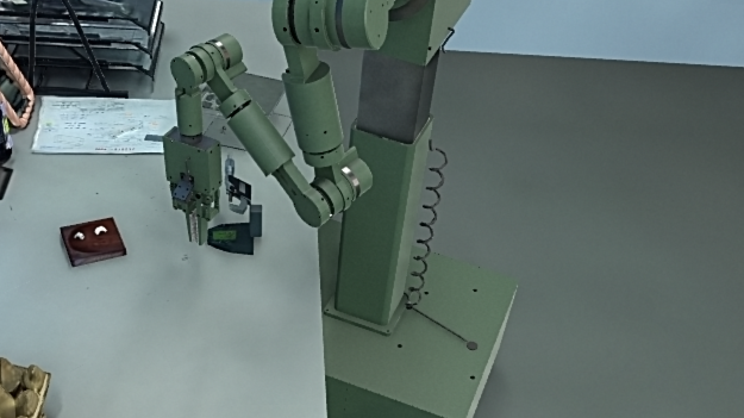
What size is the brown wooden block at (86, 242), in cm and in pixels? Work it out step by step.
Physical size ≈ 10.2 cm
Opposite edges: (65, 247), (120, 235)
Size in pixels = √((120 − 65)² + (247 − 235)²) = 56 px
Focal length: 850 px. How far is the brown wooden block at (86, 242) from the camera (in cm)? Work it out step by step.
Depth = focal length × physical size / size in pixels = 850 × 10.2 / 56 = 154.8 cm
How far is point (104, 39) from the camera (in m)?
1.95
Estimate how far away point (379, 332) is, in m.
2.10
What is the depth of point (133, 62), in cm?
199.5
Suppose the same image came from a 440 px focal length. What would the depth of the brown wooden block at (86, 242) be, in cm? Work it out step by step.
Depth = focal length × physical size / size in pixels = 440 × 10.2 / 56 = 80.1 cm
